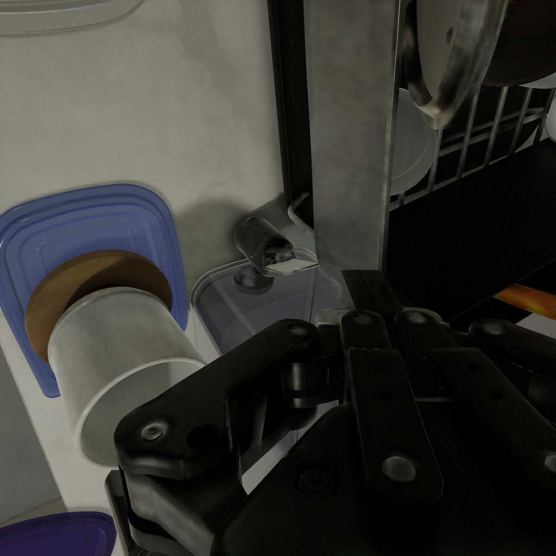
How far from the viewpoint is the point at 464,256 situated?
0.956 feet

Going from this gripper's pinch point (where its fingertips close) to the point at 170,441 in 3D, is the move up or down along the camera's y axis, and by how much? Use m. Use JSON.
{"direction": "down", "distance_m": 0.022}

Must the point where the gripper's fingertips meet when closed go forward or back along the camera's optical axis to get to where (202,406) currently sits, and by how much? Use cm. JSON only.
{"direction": "back", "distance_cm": 8.1}

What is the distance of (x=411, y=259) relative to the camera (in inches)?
11.69

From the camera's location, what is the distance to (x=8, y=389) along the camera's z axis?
619 millimetres

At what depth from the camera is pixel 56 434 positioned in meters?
0.376

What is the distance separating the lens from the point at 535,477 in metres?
0.071

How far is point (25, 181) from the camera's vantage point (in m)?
0.261

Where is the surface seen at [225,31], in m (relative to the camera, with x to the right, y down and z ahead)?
(-0.032, -0.149, 0.272)

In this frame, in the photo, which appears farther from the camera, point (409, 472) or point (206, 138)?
point (206, 138)

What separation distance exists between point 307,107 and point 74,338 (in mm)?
218

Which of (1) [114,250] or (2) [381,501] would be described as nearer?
(2) [381,501]

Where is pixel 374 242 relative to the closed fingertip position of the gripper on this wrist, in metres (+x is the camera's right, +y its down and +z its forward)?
(0.024, -0.027, 0.080)

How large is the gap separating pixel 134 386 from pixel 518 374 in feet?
0.885

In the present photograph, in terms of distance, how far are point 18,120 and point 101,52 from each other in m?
0.058

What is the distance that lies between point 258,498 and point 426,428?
36mm

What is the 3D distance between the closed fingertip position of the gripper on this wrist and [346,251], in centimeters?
11.2

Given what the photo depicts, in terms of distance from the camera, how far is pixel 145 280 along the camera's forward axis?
0.322 metres

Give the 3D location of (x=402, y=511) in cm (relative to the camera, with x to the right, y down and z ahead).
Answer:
(1.8, 3.4, 6.6)

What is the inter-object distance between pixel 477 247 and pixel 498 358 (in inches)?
7.87

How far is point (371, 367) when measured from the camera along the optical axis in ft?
0.318

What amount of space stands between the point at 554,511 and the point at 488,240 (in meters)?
0.258

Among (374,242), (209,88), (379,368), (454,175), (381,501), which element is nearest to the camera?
(381,501)

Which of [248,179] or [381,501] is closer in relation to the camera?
[381,501]

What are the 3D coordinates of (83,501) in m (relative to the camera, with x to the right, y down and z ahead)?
(-0.189, 0.218, 0.439)

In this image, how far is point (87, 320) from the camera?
0.269 meters

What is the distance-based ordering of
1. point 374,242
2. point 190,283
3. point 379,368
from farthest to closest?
point 190,283 → point 374,242 → point 379,368
